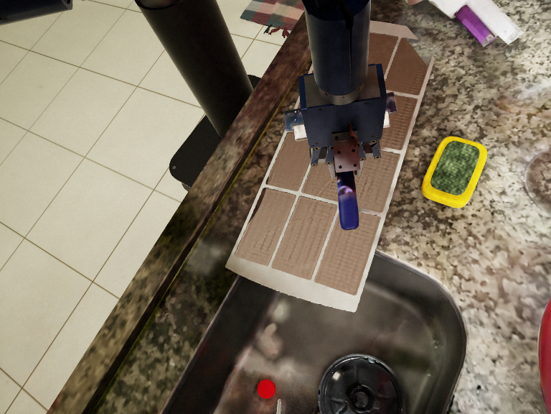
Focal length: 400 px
Is the squeegee at (349, 223) more distant from the camera than 30 cm? Format: JSON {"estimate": true}
Check whether the distance from the camera to the spot at pixel (371, 149) exceeds 20 cm. Format: JSON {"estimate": true}
What distance is there between the spot at pixel (385, 96) and the squeegee at (349, 223)? In centimetres, please. Format: JSON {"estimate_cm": 19.8}
Between the spot at pixel (323, 379) and the spot at pixel (317, 18), which is further from where the shot was taken? Format: JSON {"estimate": "spot at pixel (323, 379)"}
